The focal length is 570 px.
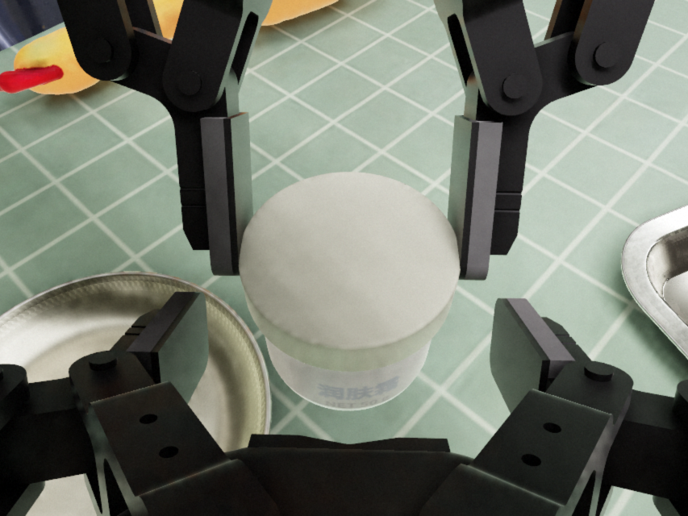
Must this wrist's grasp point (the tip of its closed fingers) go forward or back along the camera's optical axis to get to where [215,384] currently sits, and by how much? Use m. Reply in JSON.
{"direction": "forward", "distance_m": 0.081}

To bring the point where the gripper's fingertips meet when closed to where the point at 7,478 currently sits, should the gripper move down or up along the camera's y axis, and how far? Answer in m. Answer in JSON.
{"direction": "down", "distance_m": 0.021}

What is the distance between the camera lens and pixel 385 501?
0.07 metres

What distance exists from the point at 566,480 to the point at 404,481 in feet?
0.07

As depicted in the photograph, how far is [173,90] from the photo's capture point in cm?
12.0

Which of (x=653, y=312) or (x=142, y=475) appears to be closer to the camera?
(x=142, y=475)

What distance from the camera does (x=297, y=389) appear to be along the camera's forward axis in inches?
6.01

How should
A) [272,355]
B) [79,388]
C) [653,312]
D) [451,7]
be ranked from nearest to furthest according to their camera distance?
[79,388] → [451,7] → [272,355] → [653,312]

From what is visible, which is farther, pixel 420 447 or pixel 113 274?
pixel 113 274

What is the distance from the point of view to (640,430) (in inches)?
3.95

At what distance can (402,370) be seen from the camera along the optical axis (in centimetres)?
14.3

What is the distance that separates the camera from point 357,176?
5.89 inches

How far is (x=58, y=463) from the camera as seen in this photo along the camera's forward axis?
0.10 metres

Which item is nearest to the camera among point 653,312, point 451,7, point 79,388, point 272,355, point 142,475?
point 142,475

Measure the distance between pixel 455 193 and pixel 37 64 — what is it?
0.972ft

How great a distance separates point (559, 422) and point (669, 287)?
0.22 metres

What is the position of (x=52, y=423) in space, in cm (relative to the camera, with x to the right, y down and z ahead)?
(-5.2, 2.9, 10.1)

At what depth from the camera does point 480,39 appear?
0.12m

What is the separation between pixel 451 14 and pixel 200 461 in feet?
0.34

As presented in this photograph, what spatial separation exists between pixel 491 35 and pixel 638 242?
7.32 inches

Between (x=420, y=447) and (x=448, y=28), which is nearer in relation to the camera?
(x=420, y=447)

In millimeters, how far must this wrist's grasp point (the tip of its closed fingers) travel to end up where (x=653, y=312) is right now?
155

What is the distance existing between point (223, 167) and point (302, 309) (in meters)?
0.04

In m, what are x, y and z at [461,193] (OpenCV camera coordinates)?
(0.027, -0.015, 0.132)

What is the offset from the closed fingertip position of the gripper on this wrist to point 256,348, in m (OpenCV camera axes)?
(-0.037, 0.019, 0.076)

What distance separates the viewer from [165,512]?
0.06 m

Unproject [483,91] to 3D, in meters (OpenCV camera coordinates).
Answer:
(0.029, -0.035, 0.119)
